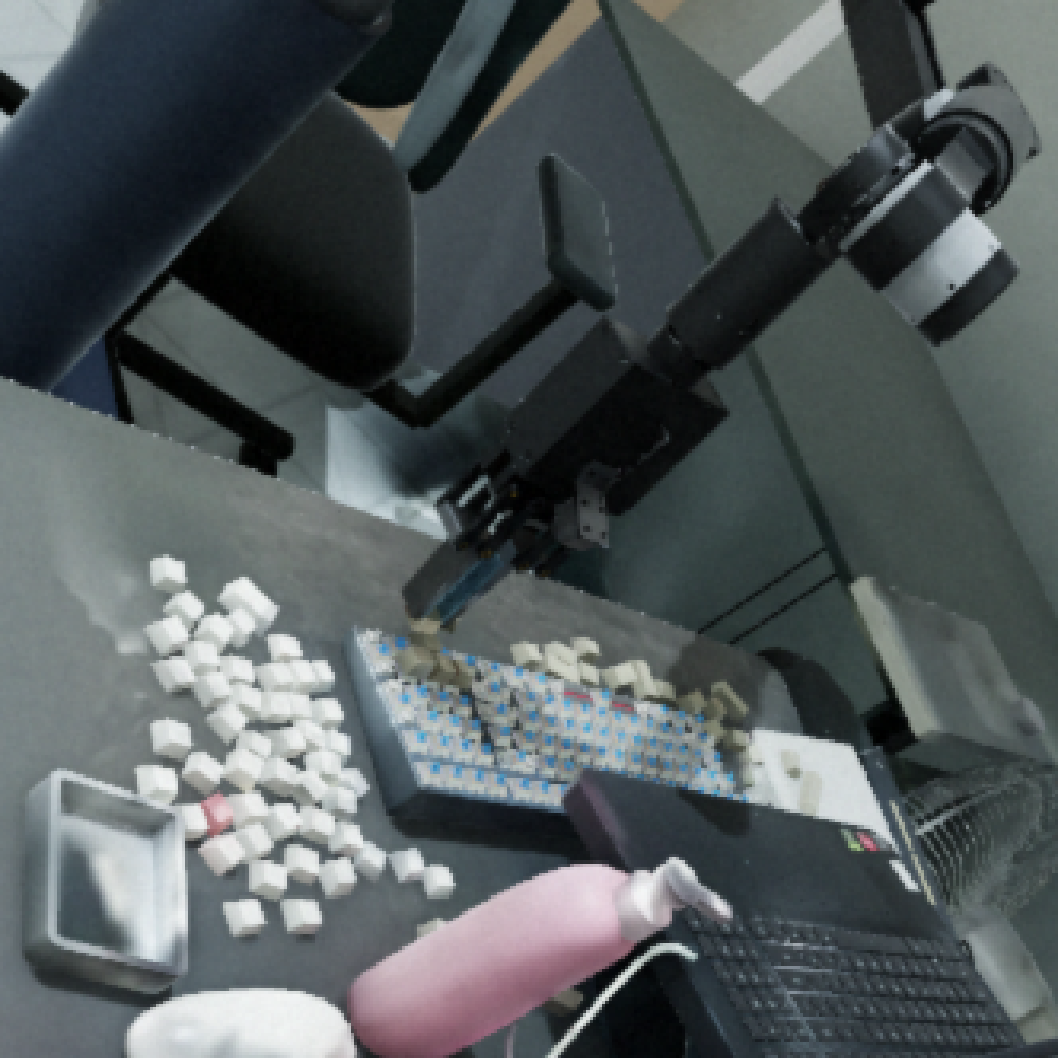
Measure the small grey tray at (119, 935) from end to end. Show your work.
Real span ~ 9.8 cm
Edges: (105, 783), (105, 980)
Apparent span = 980 - 783 = 197 px
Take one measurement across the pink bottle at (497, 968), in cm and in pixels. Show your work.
Real span ~ 6.0 cm
Edges: (465, 911), (523, 1013)
Apparent span = sqrt((523 - 465)**2 + (1013 - 911)**2) = 117 px
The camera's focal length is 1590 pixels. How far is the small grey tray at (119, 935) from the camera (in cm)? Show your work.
Distance from the camera = focal length * real span / apparent span = 1590 * 9.8 / 197 = 79.1 cm
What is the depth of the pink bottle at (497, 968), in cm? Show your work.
Distance from the camera = focal length * real span / apparent span = 1590 * 6.0 / 117 = 81.5 cm
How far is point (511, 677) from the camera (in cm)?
108.9
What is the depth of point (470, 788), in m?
0.97
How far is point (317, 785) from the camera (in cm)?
90.3
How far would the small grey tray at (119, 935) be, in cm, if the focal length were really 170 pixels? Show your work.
Distance from the camera = focal length * real span / apparent span = 170 * 9.8 / 197 = 8.5 cm
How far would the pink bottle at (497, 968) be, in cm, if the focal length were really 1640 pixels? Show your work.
Distance from the camera = focal length * real span / apparent span = 1640 * 6.0 / 117 = 84.1 cm
